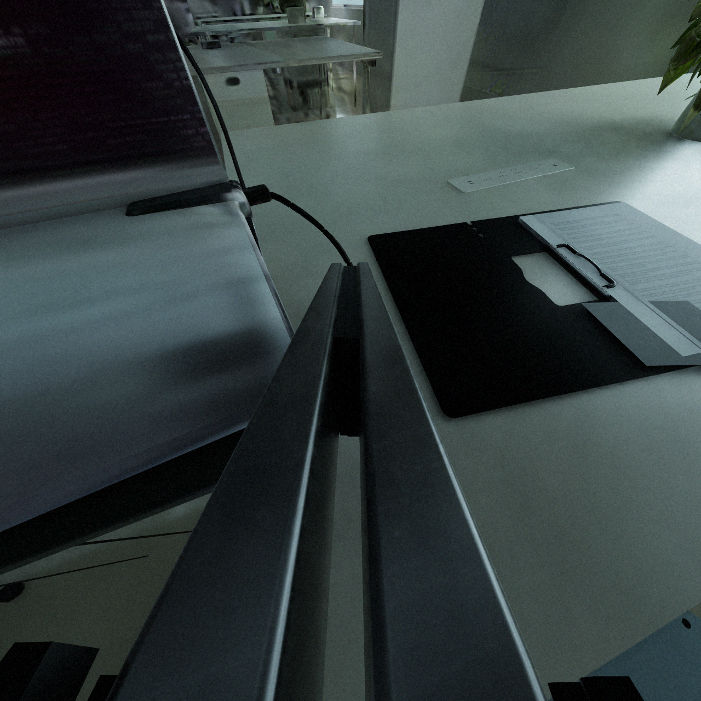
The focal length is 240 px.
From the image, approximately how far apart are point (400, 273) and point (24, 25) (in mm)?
347

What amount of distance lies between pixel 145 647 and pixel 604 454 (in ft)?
1.049

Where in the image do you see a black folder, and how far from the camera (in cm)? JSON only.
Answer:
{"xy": [496, 315], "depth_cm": 30.3}

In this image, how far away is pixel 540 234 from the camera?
389mm

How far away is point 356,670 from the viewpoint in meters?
0.149

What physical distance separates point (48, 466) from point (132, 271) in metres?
0.121

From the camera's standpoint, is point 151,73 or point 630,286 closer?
point 151,73

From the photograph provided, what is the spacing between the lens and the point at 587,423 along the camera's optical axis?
0.229 m

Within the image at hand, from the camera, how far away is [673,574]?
170 millimetres

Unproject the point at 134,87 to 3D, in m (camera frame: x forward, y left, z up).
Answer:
(0.170, 0.152, 0.185)

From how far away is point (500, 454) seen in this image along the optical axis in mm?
216

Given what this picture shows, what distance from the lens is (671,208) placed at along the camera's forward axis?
1.444ft

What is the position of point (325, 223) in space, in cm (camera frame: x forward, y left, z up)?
(44.4, 4.6, 23.4)

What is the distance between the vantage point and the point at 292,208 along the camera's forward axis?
23.8 centimetres

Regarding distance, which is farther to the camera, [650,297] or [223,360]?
[650,297]

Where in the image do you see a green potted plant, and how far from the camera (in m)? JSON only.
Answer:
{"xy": [683, 55], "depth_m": 0.593}

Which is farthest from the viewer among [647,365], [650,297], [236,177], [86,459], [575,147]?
[575,147]

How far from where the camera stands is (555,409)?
0.238 metres

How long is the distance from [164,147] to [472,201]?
501 mm

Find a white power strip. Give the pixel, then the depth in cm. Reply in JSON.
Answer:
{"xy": [499, 178], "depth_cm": 52.4}
